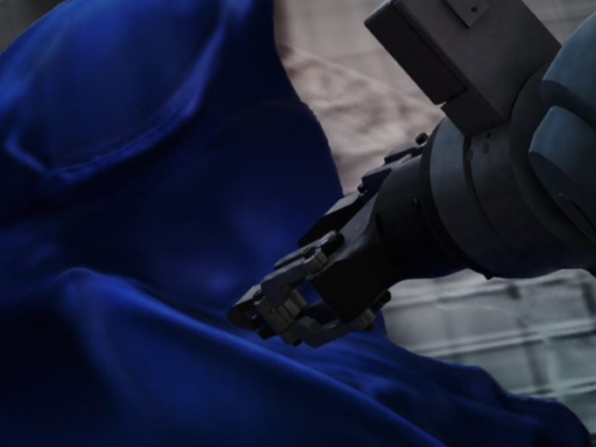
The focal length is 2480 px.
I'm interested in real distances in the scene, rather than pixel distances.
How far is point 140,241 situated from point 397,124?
0.19 meters

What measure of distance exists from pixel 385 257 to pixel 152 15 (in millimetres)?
339

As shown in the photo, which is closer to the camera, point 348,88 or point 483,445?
point 483,445

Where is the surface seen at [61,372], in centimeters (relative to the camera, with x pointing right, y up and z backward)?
(-10.8, -6.8, -113.5)

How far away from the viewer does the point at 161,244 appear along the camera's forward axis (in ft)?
3.92

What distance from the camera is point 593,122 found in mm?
829

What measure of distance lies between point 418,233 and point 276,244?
0.26 meters

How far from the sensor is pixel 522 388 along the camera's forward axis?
1.20 m

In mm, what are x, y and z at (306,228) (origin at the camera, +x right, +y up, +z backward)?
(4, -2, -1239)

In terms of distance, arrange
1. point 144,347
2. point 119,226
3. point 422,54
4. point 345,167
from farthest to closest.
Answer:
1. point 345,167
2. point 119,226
3. point 144,347
4. point 422,54

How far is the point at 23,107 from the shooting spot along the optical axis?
1244 mm

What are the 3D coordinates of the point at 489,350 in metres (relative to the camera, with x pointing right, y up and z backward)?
(0.094, -0.062, -1.218)

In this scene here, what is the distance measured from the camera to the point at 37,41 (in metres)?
1.26

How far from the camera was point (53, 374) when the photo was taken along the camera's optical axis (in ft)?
3.73

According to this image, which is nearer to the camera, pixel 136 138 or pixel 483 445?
pixel 483 445

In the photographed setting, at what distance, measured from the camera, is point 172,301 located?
1158 millimetres

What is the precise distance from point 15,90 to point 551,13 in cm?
31.1

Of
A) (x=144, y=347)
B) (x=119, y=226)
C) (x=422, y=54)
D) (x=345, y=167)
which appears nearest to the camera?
(x=422, y=54)

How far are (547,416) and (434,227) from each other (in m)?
0.27

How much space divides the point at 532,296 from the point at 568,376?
5.3 centimetres

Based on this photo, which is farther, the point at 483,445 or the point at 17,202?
the point at 17,202

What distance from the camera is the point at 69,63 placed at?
1.25m

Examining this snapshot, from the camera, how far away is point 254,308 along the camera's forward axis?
1.06m
